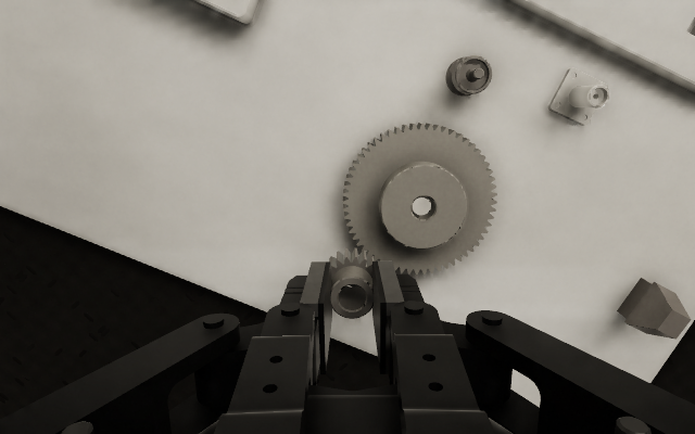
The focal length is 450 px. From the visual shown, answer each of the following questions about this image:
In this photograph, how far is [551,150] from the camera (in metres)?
0.188

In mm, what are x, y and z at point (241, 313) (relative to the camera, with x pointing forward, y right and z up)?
(215, -50, -46)

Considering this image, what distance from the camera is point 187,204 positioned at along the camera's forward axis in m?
0.195

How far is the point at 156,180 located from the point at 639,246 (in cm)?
21.1

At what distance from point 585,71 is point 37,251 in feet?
0.823

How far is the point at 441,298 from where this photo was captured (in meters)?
0.205

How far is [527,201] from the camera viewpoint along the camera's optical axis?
0.634 ft

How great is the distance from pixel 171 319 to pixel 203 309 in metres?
0.017

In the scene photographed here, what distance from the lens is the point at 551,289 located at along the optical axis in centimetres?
20.3

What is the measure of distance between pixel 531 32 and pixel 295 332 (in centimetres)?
14.9

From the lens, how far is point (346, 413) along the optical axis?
0.079m

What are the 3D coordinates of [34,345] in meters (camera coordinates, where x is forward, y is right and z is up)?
(0.220, -0.153, -0.063)

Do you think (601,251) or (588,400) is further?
(601,251)

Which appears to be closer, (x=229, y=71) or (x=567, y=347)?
(x=567, y=347)

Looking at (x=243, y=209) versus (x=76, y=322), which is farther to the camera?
(x=76, y=322)

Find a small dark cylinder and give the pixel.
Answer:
(468, 83)

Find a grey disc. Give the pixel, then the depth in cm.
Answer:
[376, 196], 18.3 cm

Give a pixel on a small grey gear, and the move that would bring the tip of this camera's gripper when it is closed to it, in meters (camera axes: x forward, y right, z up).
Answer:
(359,272), offset (0.002, 0.003, 0.007)

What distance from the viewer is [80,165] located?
0.191 m

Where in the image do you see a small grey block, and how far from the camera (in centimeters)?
(660, 305), 18.3 centimeters

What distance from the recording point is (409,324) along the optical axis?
108 mm
